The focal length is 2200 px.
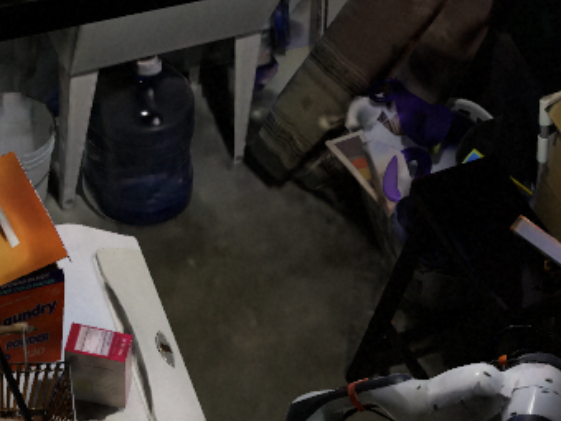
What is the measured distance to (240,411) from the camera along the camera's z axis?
5.44 m

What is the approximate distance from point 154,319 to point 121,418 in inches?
12.42

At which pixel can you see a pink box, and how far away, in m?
[99, 375], 4.192 m

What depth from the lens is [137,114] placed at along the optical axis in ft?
18.24

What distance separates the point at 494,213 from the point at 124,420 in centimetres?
121.2

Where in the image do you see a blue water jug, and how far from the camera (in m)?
(152, 94), 5.579 m

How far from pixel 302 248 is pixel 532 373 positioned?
7.141ft

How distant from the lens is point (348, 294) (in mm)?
5742

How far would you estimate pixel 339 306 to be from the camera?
571.1cm

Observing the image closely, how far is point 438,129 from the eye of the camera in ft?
18.73

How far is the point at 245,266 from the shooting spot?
18.945 ft

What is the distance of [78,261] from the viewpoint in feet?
14.75

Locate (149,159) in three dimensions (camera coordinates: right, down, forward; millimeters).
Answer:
(-336, -131, 5641)

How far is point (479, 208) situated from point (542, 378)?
1408mm

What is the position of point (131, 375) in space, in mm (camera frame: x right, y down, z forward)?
(-290, 321, 4276)

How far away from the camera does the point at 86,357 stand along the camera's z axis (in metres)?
4.16
